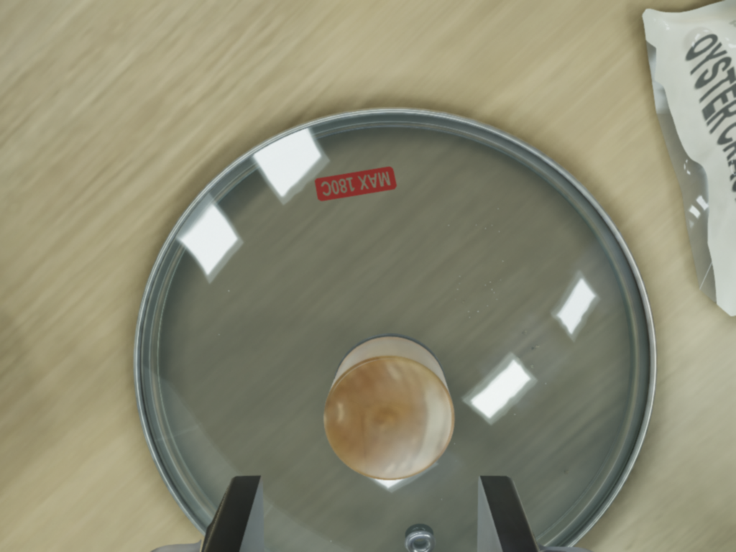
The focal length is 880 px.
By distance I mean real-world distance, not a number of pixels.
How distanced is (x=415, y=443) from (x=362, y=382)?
0.022 meters

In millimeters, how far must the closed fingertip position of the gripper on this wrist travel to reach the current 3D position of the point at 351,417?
50

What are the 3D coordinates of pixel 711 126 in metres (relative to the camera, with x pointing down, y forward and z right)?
(-0.046, 0.269, 0.105)

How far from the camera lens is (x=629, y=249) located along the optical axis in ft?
0.902

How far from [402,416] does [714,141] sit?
12.9cm

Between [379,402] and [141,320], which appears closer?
[379,402]

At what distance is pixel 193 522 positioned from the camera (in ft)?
0.967

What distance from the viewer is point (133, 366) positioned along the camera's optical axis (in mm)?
288

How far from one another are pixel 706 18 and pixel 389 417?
6.06 inches

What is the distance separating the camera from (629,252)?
275 millimetres

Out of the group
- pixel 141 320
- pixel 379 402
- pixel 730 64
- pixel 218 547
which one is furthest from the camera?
pixel 141 320

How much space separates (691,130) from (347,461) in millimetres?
147

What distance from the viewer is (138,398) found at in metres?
0.289

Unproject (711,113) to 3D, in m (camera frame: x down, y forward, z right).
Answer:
(-0.049, 0.267, 0.104)

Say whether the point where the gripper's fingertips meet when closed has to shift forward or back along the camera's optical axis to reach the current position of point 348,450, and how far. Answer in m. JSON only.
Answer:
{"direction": "forward", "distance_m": 0.050}

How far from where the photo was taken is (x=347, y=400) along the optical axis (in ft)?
0.785

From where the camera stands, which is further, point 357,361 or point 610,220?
point 610,220

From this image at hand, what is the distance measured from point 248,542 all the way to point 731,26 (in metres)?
0.205

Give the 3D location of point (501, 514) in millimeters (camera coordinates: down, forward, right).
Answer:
(45, 167, 25)

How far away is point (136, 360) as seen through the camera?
0.940 feet

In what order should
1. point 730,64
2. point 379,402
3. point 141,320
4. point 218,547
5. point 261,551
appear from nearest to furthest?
point 218,547 < point 261,551 < point 379,402 < point 730,64 < point 141,320

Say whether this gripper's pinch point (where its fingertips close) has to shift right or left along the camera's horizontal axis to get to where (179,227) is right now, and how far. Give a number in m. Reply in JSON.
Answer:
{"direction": "left", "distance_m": 0.061}

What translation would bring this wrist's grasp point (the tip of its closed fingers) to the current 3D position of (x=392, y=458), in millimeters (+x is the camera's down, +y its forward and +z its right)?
(-2, 50, 6)

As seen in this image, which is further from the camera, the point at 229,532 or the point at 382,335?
the point at 382,335

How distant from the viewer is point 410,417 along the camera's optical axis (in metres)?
0.239

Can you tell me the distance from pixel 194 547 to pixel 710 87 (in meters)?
0.200

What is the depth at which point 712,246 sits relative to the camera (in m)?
0.280
